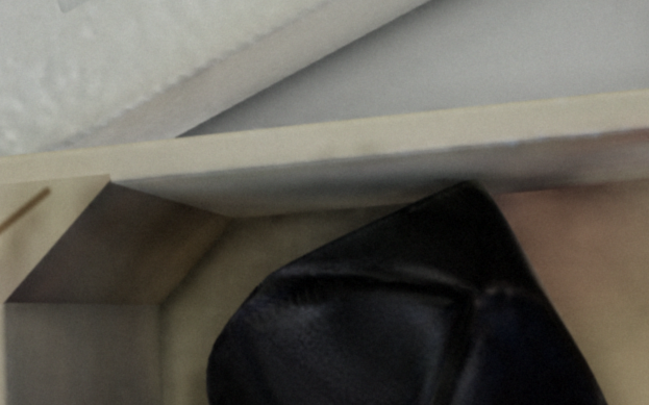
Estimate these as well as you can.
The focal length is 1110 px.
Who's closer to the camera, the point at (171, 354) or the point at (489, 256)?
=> point at (489, 256)
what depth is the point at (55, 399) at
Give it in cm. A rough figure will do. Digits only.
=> 15
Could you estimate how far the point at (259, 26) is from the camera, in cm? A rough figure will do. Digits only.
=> 18
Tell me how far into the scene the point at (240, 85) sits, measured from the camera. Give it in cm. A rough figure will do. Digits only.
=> 19
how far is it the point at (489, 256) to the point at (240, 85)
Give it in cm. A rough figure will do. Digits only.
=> 6
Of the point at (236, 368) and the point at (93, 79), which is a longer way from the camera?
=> point at (93, 79)
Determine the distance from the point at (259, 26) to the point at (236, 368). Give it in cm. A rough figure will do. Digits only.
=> 6
